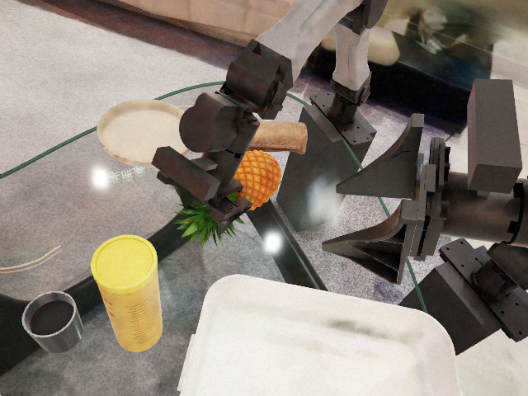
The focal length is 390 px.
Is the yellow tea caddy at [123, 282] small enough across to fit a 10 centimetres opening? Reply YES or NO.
YES.
